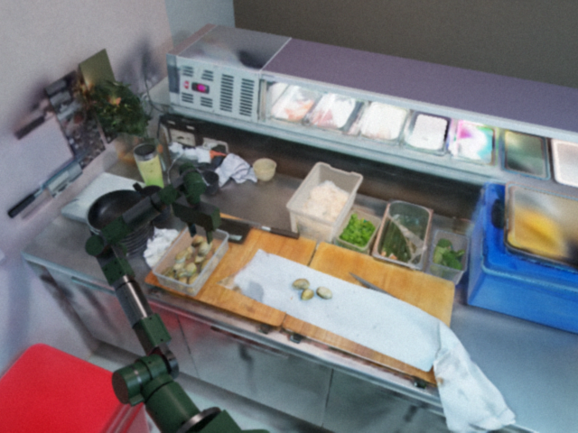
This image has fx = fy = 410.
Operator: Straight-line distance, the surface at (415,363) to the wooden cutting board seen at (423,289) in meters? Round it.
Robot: ~0.3 meters
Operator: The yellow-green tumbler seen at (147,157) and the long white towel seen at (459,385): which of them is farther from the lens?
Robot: It's the yellow-green tumbler.
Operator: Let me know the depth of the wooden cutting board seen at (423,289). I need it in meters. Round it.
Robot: 1.4 meters from the camera.
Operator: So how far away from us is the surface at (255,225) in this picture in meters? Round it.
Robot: About 1.6 meters.
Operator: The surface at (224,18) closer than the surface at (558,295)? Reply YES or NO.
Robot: NO
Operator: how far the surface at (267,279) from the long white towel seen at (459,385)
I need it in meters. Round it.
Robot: The distance is about 0.7 meters.
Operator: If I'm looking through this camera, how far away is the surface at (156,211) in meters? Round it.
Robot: The camera is 1.2 meters from the surface at (156,211).
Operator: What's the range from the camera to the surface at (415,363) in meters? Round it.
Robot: The camera is 1.2 meters from the surface at (415,363).
